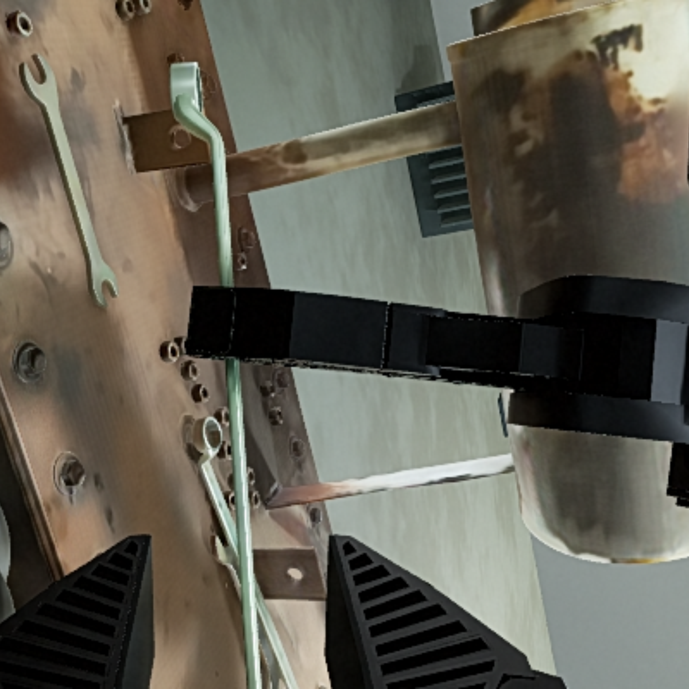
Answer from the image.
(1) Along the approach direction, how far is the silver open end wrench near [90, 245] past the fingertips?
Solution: 39.4 centimeters.
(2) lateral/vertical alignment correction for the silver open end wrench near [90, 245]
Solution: 9.1 centimeters left / 0.5 centimeters up.
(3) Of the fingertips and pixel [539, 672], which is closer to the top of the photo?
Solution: The fingertips.
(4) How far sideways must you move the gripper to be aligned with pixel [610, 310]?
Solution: 12.8 centimeters right.
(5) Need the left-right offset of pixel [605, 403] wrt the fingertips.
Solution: 12.5 centimeters right.
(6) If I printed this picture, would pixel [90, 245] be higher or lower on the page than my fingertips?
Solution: Higher.
